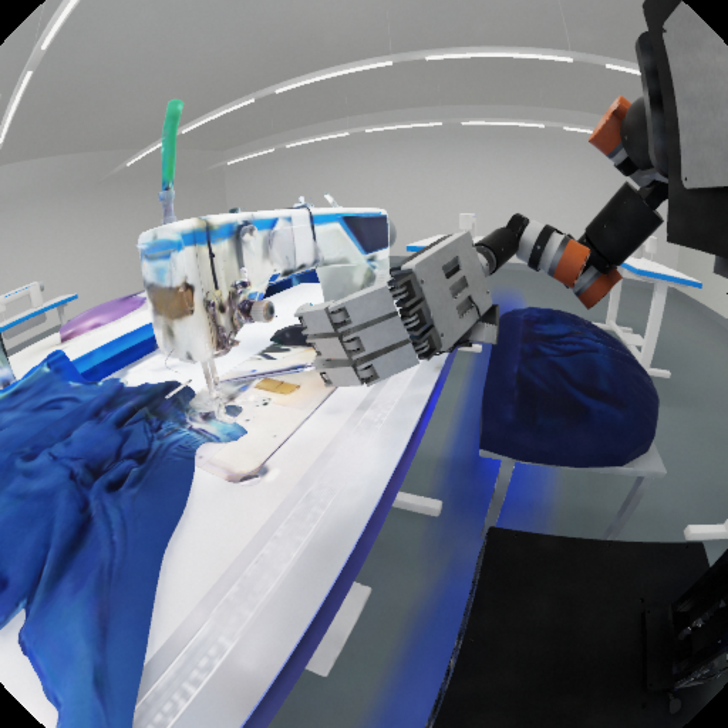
In this image, is the white sewing machine at column 199, row 279 over 50cm away from the camera?

no

Give the depth of the blue garment at column 103, row 541 relative to the camera. I need it in cm.

16.6cm

How far is the spot at column 659, row 572 from where the picture was taken? I need it in cm.

38.7cm

Is the spot at column 373, row 276 less than 30cm away from where the picture was taken?

no

Check whether the spot at column 290, row 248 lies at a greater depth than the spot at column 533, row 444.

no

The spot at column 290, row 248 and the blue garment at column 103, row 541: distance? I need it in cm.

33.8cm

The spot at column 373, row 276 to the white sewing machine at column 199, row 279, how far? I need it in cm.

35.8cm

Could you estimate how far the spot at column 410, row 275 is from the camera? I need it in cm.

30.9cm

